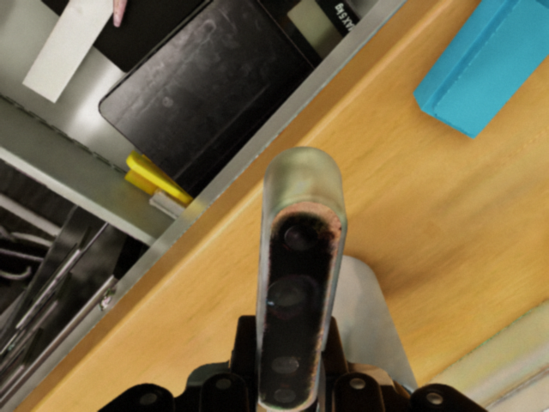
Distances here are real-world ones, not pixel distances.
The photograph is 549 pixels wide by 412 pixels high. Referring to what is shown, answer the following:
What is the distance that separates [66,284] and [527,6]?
0.577 meters

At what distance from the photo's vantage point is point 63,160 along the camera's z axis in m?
0.419

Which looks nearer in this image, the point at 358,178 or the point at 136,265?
the point at 358,178

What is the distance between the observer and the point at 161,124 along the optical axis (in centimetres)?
40.6

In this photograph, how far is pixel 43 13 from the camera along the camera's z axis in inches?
15.05

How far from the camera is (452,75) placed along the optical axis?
228mm

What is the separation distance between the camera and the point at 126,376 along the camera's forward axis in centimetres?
39.1

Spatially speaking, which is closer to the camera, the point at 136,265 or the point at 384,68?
the point at 384,68

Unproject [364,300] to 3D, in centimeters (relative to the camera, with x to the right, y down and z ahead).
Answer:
(4.9, 5.1, 27.9)

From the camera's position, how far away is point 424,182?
0.934 feet

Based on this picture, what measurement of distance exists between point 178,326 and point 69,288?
0.296m

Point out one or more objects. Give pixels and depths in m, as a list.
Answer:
- white strip (65,58): 0.372 m
- scissors (120,3): 0.344 m
- blue rectangular block (516,32): 0.212 m

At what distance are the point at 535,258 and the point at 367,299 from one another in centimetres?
11.7

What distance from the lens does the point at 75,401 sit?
411 millimetres

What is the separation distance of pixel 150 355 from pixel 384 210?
20.4 cm

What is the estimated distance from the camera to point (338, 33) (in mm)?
365

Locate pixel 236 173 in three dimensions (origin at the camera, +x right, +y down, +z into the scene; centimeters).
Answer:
(-2.5, -2.1, 33.2)

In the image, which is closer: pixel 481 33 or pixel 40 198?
pixel 481 33
